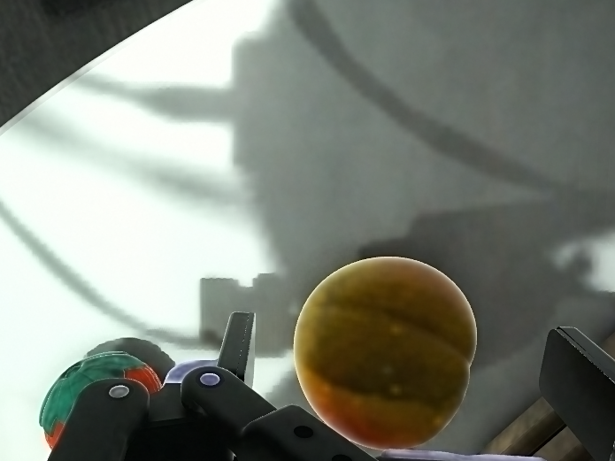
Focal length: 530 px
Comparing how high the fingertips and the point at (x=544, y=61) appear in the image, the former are lower.
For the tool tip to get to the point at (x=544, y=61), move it 5.1 cm to the right, 8.2 cm up and 3.4 cm forward.
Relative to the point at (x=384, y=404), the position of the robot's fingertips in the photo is higher.
